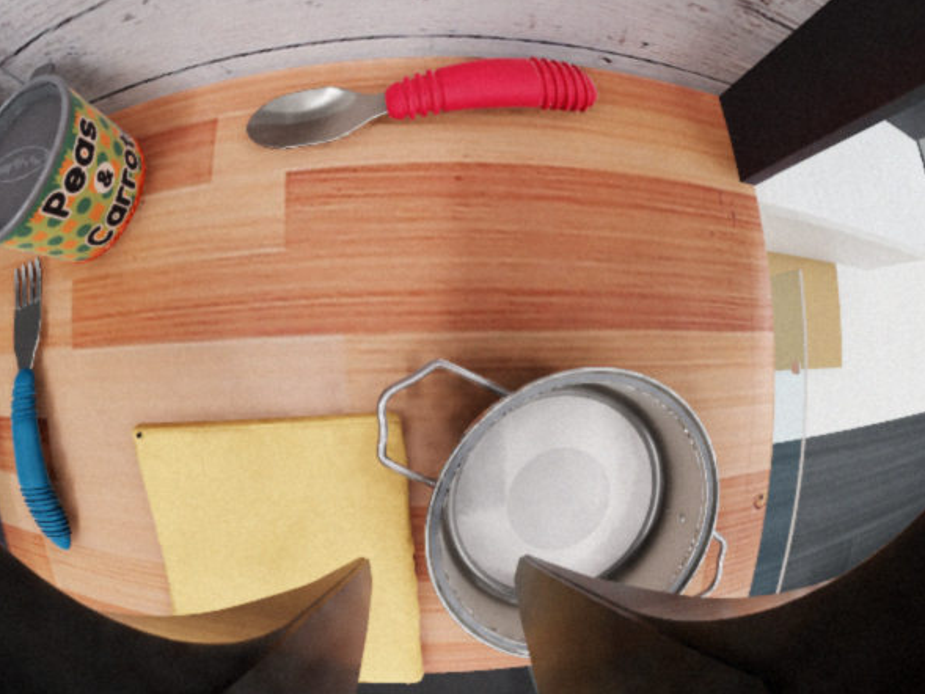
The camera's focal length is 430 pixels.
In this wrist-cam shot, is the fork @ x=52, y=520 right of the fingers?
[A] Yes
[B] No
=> B
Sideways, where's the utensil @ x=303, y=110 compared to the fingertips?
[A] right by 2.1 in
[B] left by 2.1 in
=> B
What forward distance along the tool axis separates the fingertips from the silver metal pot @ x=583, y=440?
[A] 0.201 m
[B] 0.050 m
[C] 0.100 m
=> B
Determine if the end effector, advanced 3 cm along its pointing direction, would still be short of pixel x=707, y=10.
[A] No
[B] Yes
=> B
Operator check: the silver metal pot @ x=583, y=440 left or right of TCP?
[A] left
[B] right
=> B
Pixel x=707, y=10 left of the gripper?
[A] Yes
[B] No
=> B
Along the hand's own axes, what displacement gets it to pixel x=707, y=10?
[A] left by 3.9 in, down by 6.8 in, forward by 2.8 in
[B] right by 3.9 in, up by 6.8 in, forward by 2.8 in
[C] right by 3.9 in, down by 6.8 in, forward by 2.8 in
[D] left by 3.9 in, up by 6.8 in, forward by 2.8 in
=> B
